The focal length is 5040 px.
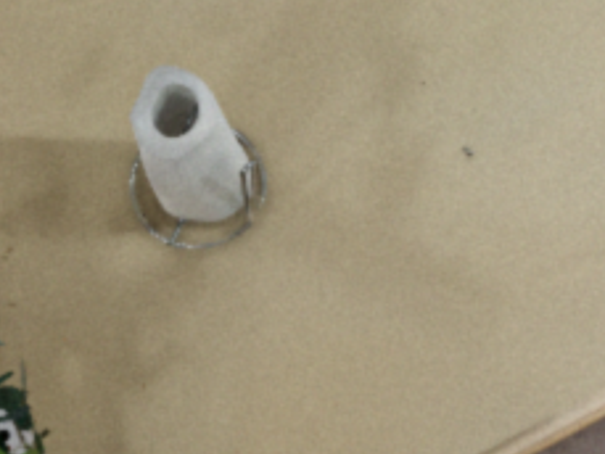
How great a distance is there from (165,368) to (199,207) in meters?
0.161

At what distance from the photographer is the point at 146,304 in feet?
15.424

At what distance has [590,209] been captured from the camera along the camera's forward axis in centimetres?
472.1

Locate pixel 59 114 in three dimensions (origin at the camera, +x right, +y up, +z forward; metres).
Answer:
(-0.228, 0.106, 4.735)

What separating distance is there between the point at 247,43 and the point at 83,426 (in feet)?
1.296

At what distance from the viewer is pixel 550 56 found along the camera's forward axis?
4748 mm

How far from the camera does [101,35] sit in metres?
4.750

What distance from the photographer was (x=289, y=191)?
472.2cm

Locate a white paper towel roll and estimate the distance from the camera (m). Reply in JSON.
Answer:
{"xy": [204, 154], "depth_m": 4.484}

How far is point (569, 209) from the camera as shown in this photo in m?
4.721

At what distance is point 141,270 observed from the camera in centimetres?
470.7

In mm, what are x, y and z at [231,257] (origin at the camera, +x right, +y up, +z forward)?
(-67, -28, 4710)

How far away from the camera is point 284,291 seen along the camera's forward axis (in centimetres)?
470.4
